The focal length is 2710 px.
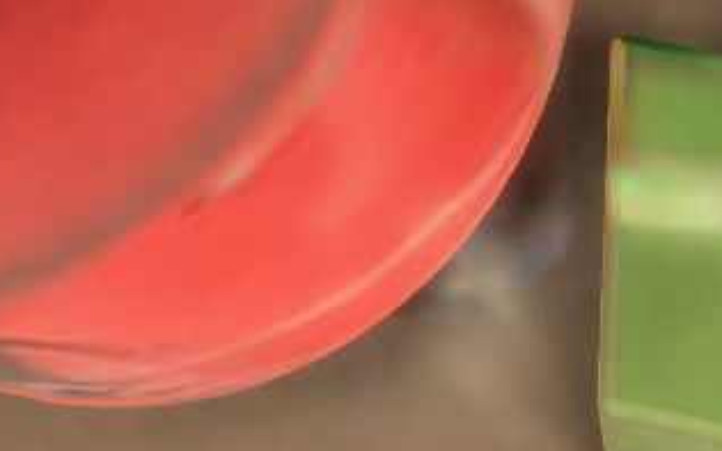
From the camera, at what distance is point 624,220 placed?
0.337 metres

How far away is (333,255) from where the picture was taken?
1.088ft

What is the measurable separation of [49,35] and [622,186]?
0.324ft

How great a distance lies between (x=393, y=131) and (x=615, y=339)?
0.039 metres

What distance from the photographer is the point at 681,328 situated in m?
0.332

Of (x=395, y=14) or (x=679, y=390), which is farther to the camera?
(x=679, y=390)

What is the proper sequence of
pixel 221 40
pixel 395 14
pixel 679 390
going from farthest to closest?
pixel 679 390 → pixel 395 14 → pixel 221 40

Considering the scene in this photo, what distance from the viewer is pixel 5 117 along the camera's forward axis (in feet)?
0.883

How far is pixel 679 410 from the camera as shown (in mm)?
329

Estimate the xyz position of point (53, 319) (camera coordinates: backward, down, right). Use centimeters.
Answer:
(-31.6, 1.1, -3.6)

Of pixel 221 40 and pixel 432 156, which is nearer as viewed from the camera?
pixel 221 40

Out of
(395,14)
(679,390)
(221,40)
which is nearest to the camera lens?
(221,40)

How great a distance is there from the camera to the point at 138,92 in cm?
28.0

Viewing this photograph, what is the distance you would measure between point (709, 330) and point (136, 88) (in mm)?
88

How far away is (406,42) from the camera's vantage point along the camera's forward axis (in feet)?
1.032

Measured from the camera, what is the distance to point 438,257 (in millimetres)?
352

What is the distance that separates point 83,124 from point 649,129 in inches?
3.52

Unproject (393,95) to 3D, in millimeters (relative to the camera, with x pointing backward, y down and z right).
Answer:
(-317, -15, 4)

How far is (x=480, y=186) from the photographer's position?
34.7 cm

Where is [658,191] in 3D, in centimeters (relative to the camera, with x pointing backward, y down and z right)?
(-33.7, -0.4, 3.7)

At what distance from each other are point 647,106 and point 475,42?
1.03 inches
